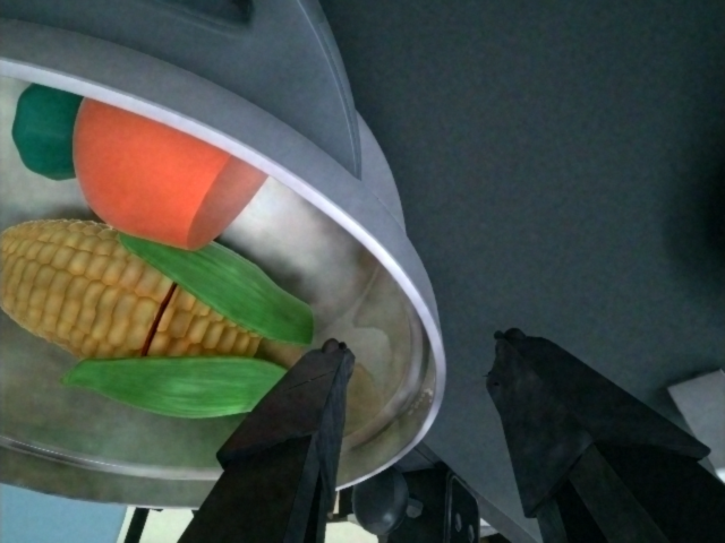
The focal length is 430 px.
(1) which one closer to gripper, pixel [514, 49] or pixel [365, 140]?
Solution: Pixel [365, 140]
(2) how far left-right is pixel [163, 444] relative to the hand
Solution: Left by 2.7 inches
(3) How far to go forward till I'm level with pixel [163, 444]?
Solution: ~0.3 inches
